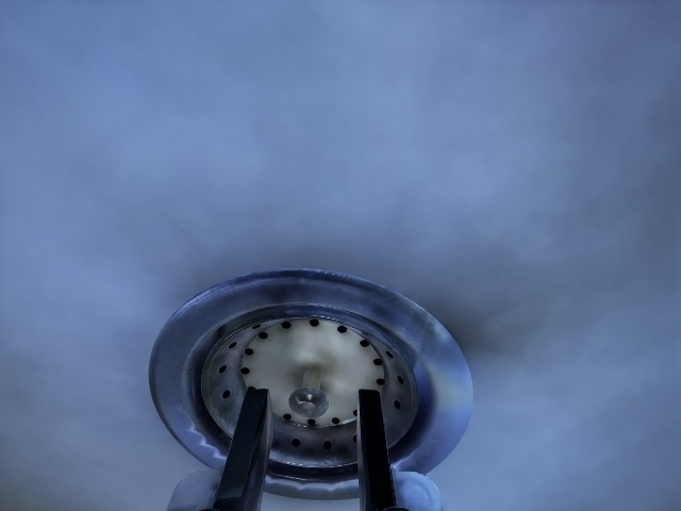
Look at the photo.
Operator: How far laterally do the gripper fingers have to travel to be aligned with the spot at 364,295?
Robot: 15 mm right
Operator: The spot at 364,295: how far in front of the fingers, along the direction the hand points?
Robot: 7 mm
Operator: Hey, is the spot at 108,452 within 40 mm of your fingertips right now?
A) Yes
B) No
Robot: B)
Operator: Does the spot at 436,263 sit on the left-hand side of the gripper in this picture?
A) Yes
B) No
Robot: B)
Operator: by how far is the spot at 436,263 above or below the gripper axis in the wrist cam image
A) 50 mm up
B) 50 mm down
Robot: A)
